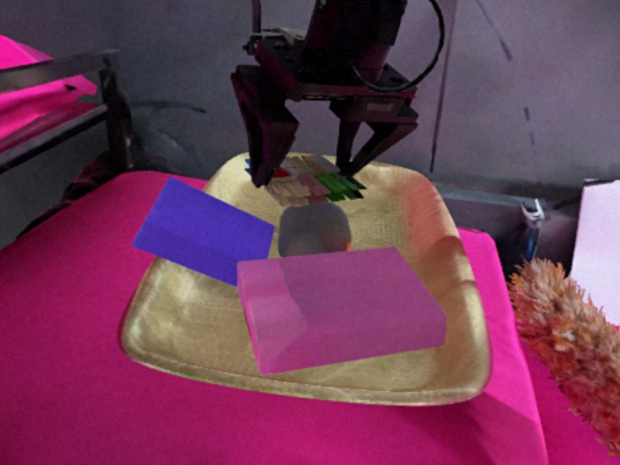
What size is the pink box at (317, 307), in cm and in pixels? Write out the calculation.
Real size ≈ 12.5 cm
Edges: (245, 319), (427, 289)
Apparent size = √((427 − 245)² + (319 − 289)²) = 184 px
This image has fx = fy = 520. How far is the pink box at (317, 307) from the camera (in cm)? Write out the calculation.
Distance from the camera = focal length × real size ÷ apparent size = 520 × 12.5 ÷ 184 = 35.3 cm
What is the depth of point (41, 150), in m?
0.476
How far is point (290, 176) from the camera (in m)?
0.397
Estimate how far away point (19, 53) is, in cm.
56.1
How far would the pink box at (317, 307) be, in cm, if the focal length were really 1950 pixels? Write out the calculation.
Distance from the camera = focal length × real size ÷ apparent size = 1950 × 12.5 ÷ 184 = 132.5 cm
